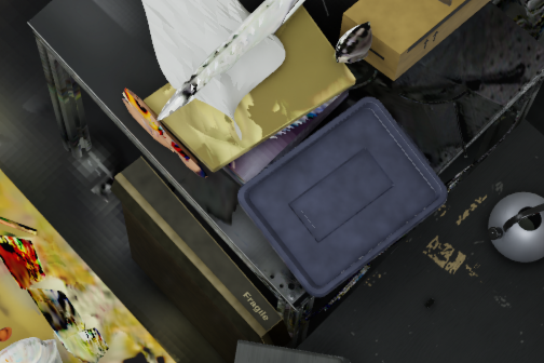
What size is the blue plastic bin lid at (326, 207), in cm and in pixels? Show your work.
Actual size ≈ 35.3 cm
Edges: (273, 249), (413, 140)
Size in pixels = √((413 - 273)² + (249 - 140)²) = 177 px
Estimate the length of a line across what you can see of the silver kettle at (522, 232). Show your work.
Actual size ≈ 13.4 cm
Edges: (521, 262), (524, 192)
Size in pixels = √((524 - 521)² + (262 - 192)²) = 70 px
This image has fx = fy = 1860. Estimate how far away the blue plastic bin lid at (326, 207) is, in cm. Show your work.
Distance from the camera = focal length · actual size / size in pixels = 1860 · 35.3 / 177 = 370.9 cm
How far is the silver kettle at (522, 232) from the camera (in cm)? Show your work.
Distance from the camera = focal length · actual size / size in pixels = 1860 · 13.4 / 70 = 356.1 cm
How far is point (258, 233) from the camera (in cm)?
356.7
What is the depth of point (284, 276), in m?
3.535
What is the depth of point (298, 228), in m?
3.505
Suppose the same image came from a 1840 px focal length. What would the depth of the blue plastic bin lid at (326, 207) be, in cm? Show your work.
Distance from the camera = focal length · actual size / size in pixels = 1840 · 35.3 / 177 = 367.0 cm
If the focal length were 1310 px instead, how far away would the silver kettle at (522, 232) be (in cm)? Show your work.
Distance from the camera = focal length · actual size / size in pixels = 1310 · 13.4 / 70 = 250.8 cm
